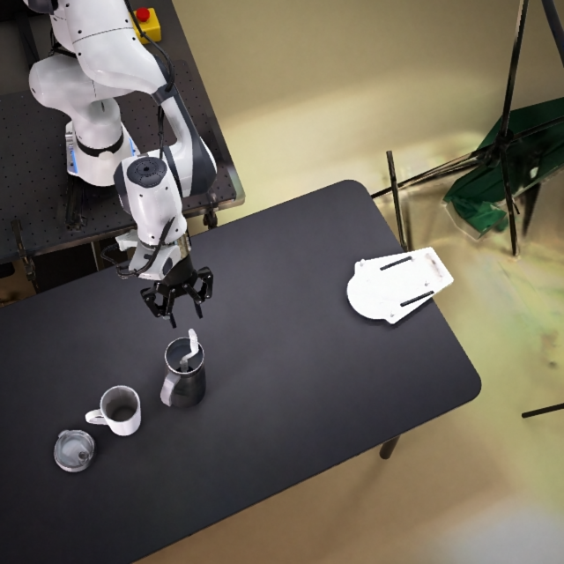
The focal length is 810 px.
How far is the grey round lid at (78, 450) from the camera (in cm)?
181.3
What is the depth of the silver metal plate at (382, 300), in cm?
213.9
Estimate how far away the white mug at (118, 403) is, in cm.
179.0
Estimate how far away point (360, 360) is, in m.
2.00
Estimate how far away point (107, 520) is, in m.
1.78
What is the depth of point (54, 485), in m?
1.80
